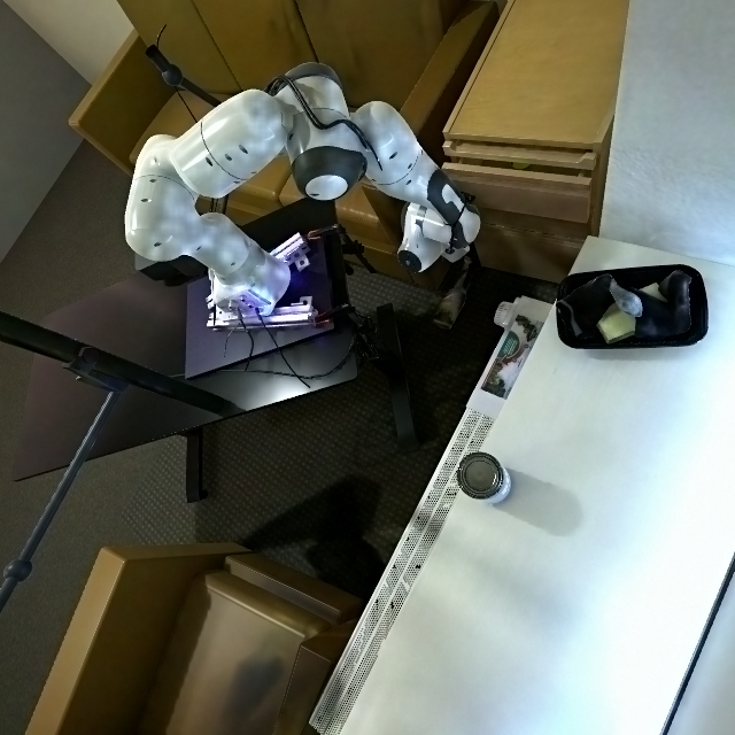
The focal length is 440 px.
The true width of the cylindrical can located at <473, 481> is 0.07 m.
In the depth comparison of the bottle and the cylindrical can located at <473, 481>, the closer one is the cylindrical can.
